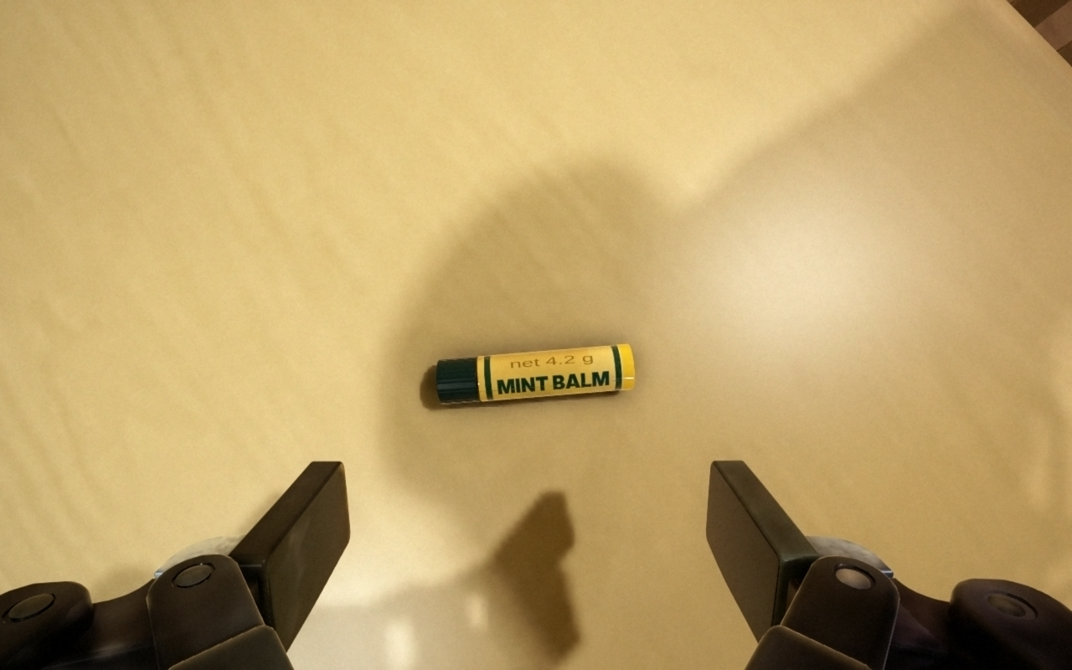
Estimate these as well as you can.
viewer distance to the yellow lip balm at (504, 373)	0.179 meters.
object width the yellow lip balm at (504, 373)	0.016 meters.
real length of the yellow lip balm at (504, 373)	0.052 meters.
